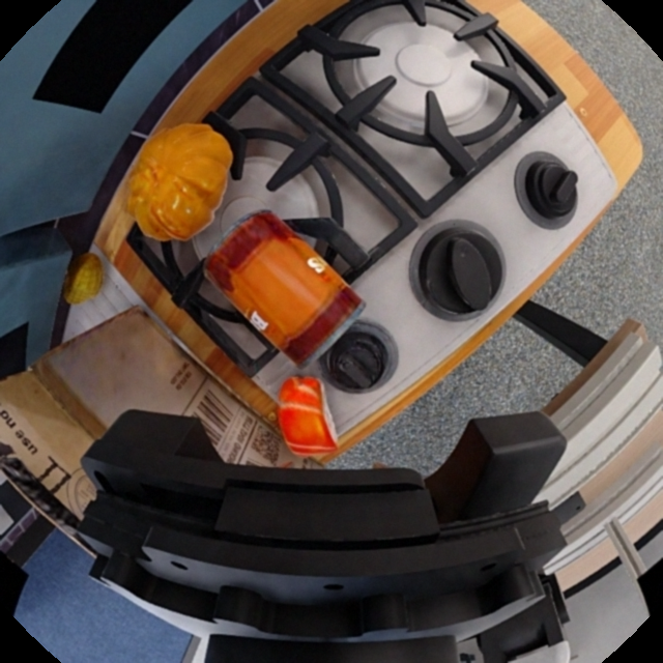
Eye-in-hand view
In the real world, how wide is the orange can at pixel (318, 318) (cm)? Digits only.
4.1

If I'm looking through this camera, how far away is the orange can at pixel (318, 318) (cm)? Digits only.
11.4

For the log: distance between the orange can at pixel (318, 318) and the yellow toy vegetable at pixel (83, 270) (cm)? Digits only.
20.1

